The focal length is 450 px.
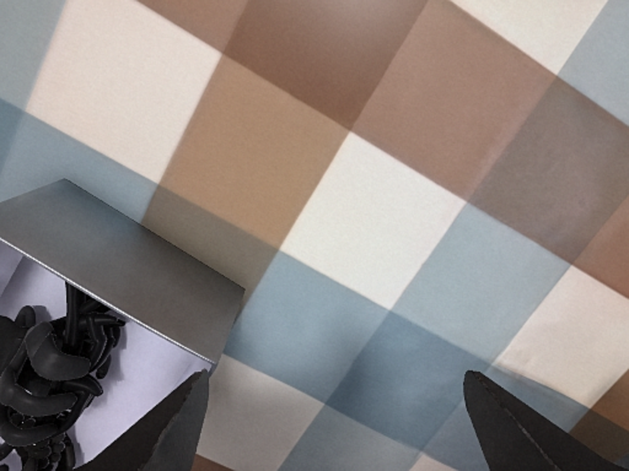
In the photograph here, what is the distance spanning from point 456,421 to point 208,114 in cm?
20.7

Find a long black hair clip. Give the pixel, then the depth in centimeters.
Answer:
[74, 318], 18.8 centimeters

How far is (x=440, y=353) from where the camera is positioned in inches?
9.23

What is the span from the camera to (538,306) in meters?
0.226

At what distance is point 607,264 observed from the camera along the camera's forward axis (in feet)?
0.719

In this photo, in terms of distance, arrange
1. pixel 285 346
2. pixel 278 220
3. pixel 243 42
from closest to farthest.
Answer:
pixel 243 42 < pixel 278 220 < pixel 285 346

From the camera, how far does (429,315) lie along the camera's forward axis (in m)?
0.228

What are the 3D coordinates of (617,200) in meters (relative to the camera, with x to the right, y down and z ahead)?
(0.142, -0.016, 0.209)

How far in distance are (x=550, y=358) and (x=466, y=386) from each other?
18.6 cm

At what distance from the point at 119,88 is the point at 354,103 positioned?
0.103 metres

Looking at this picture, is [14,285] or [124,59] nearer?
[124,59]

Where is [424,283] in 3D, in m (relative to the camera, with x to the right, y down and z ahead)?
(0.055, 0.024, 0.222)

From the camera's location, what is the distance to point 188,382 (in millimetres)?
76

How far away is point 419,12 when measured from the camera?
0.186 metres

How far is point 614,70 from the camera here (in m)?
0.192

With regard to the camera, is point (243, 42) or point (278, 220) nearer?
point (243, 42)

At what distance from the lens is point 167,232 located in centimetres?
21.3

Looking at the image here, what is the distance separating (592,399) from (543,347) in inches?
1.76
